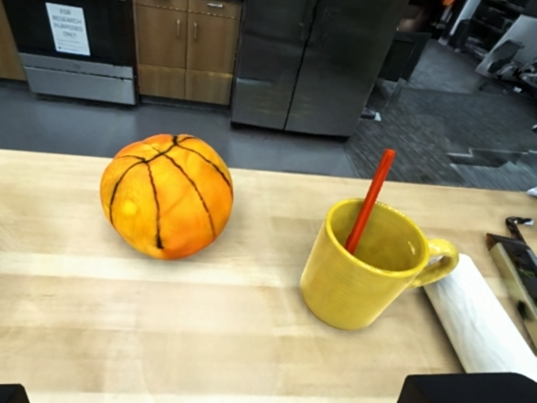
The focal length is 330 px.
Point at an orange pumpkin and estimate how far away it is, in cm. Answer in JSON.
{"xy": [162, 171], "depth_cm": 29.5}
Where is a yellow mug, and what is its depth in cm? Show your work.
Position in the image: (396, 259)
Edges: (337, 328), (406, 216)
Apparent size = √((406 − 337)² + (328 − 216)²) = 132 px
True size ≈ 12.3 cm
Distance = focal length × true size / apparent size = 330 × 12.3 / 132 = 30.8 cm
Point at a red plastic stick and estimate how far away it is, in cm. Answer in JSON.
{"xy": [378, 182], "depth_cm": 28.4}
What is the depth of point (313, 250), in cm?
30.6
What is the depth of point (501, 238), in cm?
41.8
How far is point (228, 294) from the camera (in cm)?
33.2
